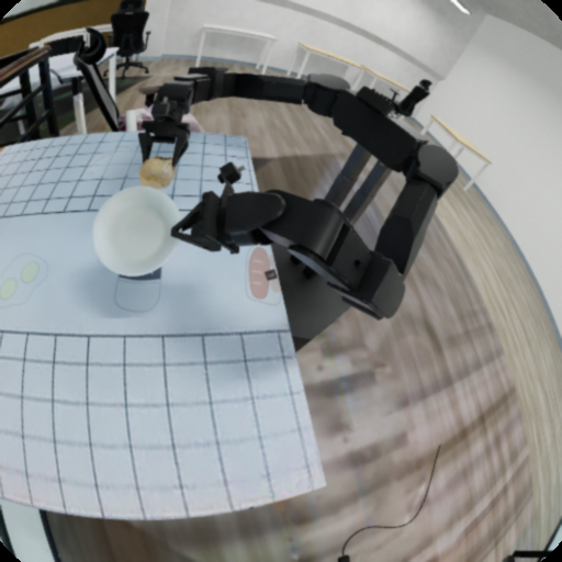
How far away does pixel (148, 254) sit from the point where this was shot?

Approximately 15.5 in.

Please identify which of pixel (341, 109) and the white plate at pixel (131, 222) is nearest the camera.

The white plate at pixel (131, 222).

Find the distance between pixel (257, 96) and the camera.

Approximately 26.2 in.

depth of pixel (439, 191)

Approximately 20.6 in.

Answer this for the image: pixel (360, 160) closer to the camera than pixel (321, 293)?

Yep.

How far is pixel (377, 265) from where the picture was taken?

Approximately 16.2 in.

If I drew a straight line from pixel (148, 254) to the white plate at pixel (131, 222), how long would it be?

Approximately 2.6 in.

